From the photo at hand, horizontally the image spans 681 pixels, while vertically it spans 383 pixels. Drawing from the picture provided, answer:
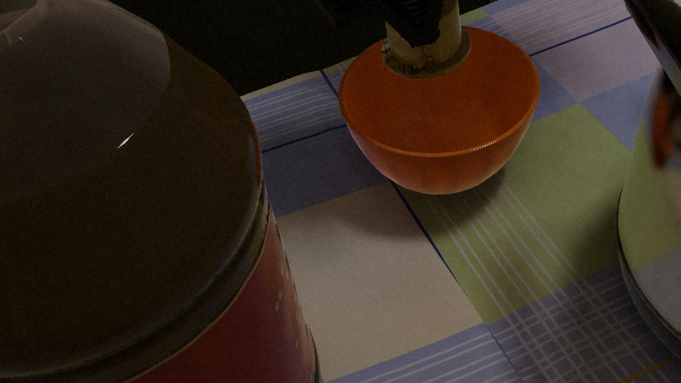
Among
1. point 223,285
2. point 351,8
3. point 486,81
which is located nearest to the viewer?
point 223,285

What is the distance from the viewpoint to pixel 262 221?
0.926 feet

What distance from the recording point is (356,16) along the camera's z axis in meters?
0.733

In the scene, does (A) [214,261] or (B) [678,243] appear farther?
(B) [678,243]

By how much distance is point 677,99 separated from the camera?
1.203 ft

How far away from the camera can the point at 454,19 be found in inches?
18.69

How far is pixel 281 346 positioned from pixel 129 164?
5.15 inches

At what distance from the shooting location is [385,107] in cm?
60.0

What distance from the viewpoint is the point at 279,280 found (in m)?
0.309

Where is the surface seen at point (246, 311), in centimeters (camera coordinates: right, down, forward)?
(-3.7, 4.7, 28.0)

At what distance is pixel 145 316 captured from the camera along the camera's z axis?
0.762 ft

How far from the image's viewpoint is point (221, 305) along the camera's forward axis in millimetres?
263

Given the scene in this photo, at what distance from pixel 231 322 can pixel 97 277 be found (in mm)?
66

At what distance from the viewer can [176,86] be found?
24.4 cm

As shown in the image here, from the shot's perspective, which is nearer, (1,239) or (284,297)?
(1,239)

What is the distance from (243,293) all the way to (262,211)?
0.107 feet

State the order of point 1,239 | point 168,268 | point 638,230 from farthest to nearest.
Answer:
point 638,230 → point 168,268 → point 1,239

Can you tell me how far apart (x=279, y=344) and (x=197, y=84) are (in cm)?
12.5

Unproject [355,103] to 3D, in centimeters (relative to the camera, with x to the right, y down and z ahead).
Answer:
(1.2, -7.0, 56.9)

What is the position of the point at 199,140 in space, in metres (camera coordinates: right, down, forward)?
(-0.049, -0.018, 0.245)

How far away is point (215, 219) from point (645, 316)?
0.321m

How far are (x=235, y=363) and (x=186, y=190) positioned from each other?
3.39 inches

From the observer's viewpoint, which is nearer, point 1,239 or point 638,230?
point 1,239
